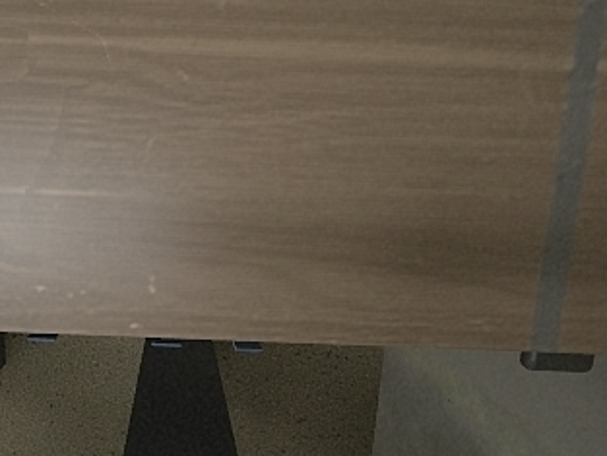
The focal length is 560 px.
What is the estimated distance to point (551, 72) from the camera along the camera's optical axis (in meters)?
0.467

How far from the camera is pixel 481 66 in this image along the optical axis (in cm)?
45.5

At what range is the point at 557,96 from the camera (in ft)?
1.542

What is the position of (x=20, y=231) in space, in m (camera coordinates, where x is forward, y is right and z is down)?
(0.387, -0.213, 0.002)

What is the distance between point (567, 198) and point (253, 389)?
1.061 metres

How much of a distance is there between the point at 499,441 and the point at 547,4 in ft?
2.394

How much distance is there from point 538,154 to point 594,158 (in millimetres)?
43

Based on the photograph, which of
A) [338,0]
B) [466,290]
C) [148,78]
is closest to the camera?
[148,78]

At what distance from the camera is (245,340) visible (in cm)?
43.4

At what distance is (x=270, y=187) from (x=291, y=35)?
0.109 metres

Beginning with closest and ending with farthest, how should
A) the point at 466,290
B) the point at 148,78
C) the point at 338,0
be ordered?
1. the point at 148,78
2. the point at 338,0
3. the point at 466,290

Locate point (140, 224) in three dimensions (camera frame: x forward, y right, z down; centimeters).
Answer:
(40.7, -12.4, -0.3)

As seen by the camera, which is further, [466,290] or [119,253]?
[466,290]

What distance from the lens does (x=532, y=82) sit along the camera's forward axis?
46.5 cm

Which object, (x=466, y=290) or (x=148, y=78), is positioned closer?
(x=148, y=78)

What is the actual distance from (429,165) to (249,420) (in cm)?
111.4

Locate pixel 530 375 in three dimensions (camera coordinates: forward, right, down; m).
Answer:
(0.911, 0.328, 0.224)

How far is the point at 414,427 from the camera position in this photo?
1.265 metres

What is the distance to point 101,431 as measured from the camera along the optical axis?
131.6 cm

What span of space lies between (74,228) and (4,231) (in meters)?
0.053

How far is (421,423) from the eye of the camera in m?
1.231

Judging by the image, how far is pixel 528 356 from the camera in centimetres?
52.2

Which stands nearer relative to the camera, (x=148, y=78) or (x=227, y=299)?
(x=148, y=78)
